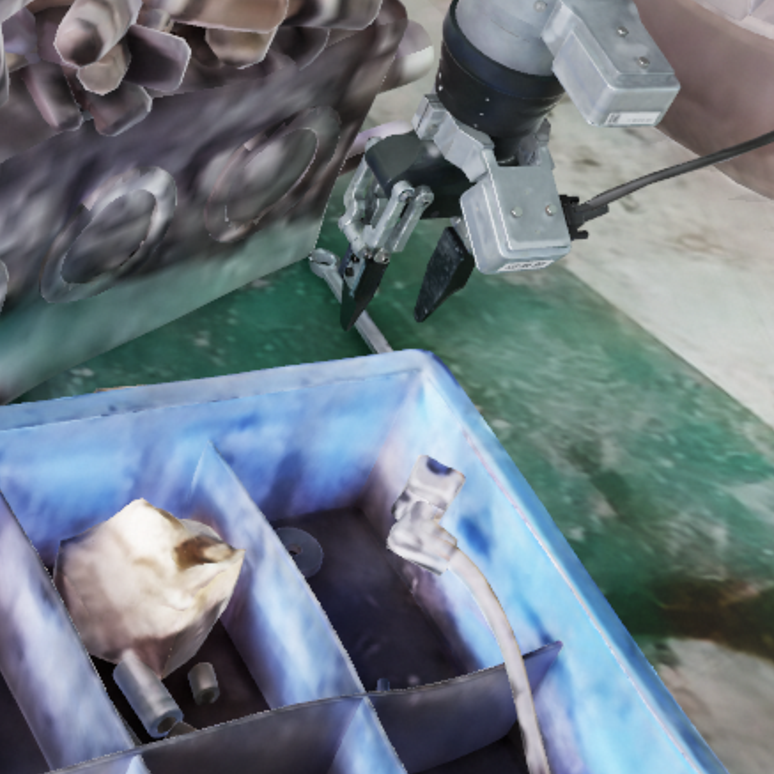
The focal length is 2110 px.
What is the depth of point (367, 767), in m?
0.850
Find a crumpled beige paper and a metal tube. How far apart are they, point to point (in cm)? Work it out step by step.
Crumpled beige paper: pixel (153, 580), depth ≈ 87.9 cm
Metal tube: pixel (130, 673), depth ≈ 88.3 cm
Gap in the image plane ≈ 4.1 cm
Depth gap = 88.3 - 87.9 = 0.4 cm
Distance = √(gap in the image plane² + depth gap²) = √(4.1² + 0.4²) = 4.1 cm
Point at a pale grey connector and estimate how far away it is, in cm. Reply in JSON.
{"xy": [441, 482], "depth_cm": 91.1}
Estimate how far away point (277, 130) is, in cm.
104.4
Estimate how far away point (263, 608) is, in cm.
90.7
